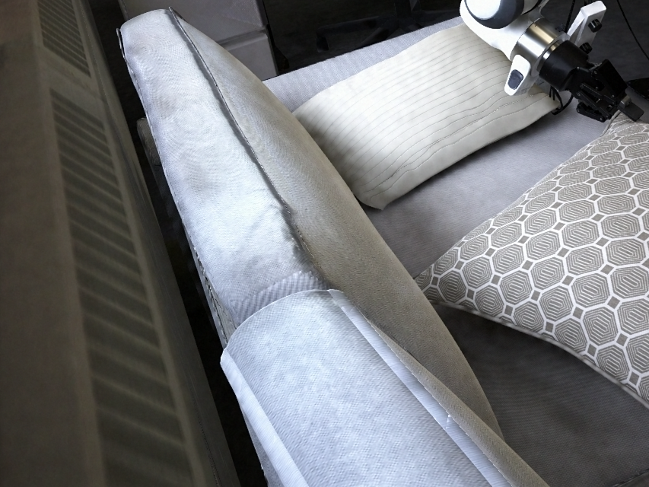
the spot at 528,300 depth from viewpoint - 111.6 cm
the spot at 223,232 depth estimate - 81.5 cm
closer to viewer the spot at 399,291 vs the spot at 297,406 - the spot at 297,406
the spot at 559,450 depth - 109.3 cm
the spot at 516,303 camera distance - 112.9 cm
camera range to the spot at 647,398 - 98.4 cm
